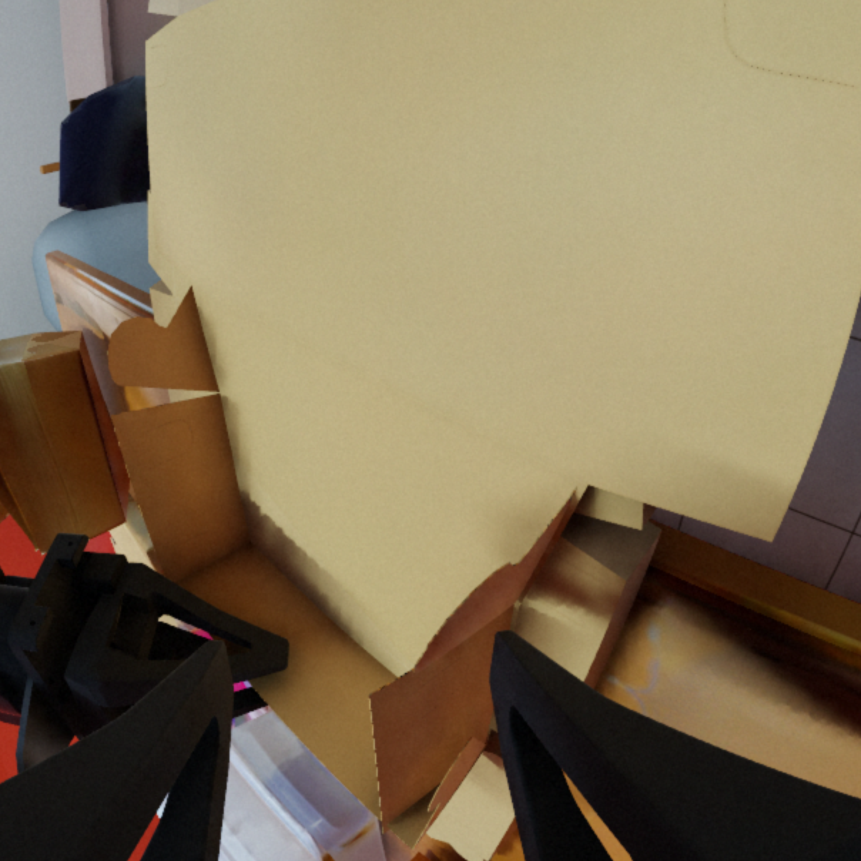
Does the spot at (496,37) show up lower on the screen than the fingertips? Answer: no
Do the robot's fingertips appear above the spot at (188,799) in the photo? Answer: yes
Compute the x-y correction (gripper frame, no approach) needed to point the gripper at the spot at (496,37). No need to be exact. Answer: right: 0.03m, up: 0.11m
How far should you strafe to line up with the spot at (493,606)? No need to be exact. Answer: right: 0.03m
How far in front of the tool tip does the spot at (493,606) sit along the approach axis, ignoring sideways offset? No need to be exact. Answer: 0.02m
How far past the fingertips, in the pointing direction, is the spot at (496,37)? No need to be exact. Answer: 0.03m
